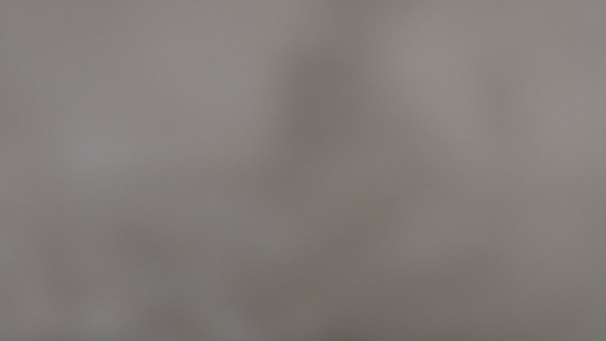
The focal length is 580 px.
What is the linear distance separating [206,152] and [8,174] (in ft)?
1.195

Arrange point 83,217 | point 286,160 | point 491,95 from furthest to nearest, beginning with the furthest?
point 83,217
point 286,160
point 491,95

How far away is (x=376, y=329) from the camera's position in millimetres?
1031

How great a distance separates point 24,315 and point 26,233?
0.189m

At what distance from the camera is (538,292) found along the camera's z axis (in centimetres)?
95.9

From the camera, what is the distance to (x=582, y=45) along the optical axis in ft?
2.640

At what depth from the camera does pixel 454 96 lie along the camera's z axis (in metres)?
0.856

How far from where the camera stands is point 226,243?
39.64 inches

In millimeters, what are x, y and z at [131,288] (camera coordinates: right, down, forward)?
(-316, 217, 1072)

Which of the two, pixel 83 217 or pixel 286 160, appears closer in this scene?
pixel 286 160

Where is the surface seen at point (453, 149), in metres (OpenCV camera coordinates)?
(0.228, -0.032, 0.886)

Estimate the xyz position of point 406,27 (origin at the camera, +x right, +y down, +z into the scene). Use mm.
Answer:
(147, -202, 828)

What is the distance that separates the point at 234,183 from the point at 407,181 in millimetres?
281

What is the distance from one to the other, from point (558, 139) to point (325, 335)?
51.8 cm

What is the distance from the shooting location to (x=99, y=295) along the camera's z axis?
1088mm

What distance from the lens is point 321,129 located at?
2.964ft

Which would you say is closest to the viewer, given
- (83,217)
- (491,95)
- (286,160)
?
(491,95)

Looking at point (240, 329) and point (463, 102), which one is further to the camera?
point (240, 329)

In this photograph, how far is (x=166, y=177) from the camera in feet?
3.195

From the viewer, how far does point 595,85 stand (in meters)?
0.822

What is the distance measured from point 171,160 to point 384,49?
15.28 inches

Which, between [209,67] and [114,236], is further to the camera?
[114,236]

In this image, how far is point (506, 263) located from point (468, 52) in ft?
1.160
